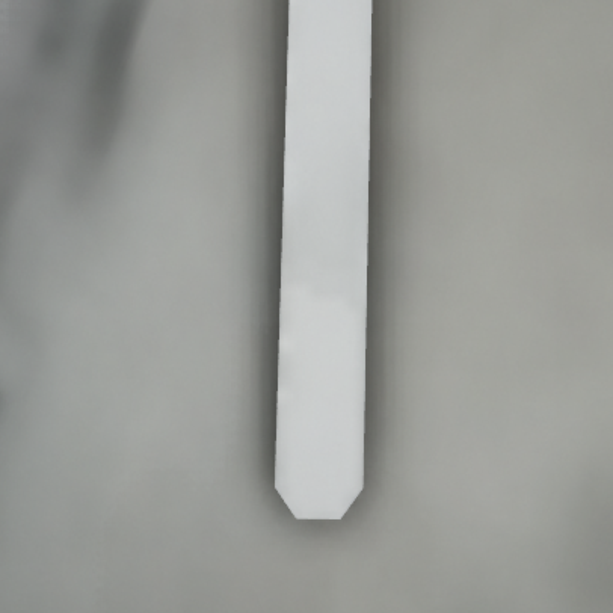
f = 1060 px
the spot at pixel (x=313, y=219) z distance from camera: 16.4 cm
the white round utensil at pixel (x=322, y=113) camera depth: 16.3 cm
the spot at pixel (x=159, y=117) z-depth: 17.6 cm
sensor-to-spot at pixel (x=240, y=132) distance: 17.6 cm
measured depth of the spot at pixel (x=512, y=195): 17.7 cm
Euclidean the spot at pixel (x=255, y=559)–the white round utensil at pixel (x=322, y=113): 7.2 cm
